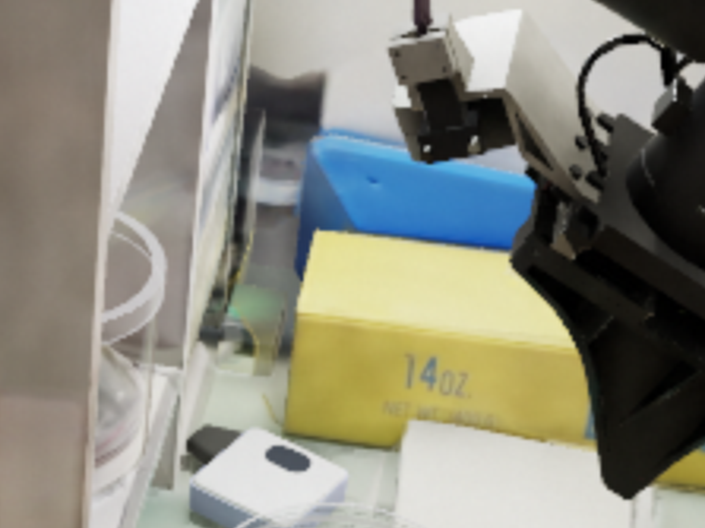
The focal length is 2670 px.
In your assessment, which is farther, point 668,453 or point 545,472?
point 545,472

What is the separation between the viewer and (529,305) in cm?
120.1

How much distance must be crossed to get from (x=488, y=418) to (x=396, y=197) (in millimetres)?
121

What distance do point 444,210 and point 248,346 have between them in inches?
4.38

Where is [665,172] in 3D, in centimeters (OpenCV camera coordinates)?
(10.4, -3.1, 90.2)

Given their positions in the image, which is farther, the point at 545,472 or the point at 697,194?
the point at 545,472

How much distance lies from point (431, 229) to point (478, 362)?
8.0 centimetres

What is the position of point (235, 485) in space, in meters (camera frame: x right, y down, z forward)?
(-0.051, 0.096, 1.163)

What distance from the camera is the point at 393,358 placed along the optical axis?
1.19 metres

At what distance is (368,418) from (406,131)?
31.5cm

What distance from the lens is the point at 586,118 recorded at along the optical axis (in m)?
0.91

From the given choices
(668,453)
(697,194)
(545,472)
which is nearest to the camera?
(697,194)

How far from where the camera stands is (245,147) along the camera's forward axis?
1.26 meters

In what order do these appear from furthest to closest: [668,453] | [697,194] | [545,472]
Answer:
[545,472] → [668,453] → [697,194]

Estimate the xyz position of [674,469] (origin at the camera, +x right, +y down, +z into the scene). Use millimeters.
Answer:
(145, 93, 1216)

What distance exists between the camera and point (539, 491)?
3.857 ft

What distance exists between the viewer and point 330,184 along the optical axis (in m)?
1.27

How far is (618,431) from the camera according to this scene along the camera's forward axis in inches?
37.69

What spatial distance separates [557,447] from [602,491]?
34 mm

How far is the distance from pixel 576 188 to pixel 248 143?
37.9 cm

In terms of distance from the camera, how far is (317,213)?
4.227ft

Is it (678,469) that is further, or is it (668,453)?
(678,469)

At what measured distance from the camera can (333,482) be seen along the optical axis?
1.17 meters
